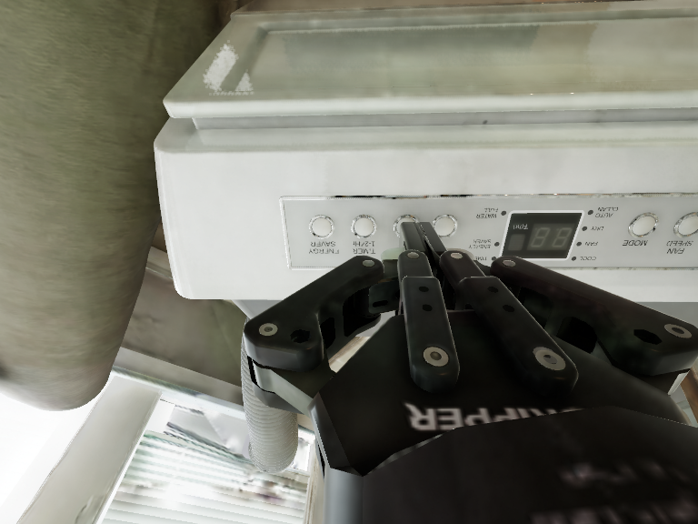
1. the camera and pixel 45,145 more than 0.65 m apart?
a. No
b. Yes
a
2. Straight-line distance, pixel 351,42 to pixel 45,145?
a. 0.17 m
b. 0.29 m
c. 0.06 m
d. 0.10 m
b
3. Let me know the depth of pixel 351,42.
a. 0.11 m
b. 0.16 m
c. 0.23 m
c
